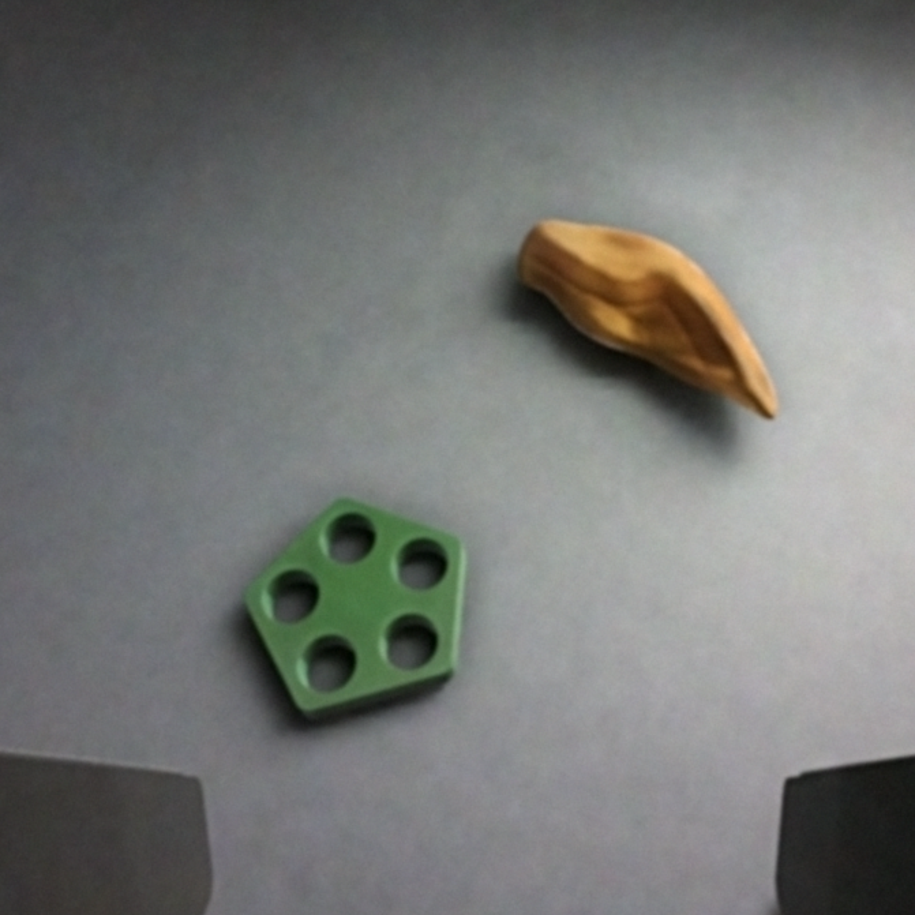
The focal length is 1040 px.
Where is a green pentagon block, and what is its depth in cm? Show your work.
Location: (347, 593)
Opposite edges: (257, 628), (464, 570)
Size in the image = sqrt((464 - 257)^2 + (628 - 570)^2) = 215 px
Actual size: about 4.9 cm
Distance from the camera = focal length * actual size / size in the image = 1040 * 4.9 / 215 = 23.7 cm
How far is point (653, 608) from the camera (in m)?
0.25
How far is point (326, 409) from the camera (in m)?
0.28
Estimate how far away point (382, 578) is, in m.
0.24
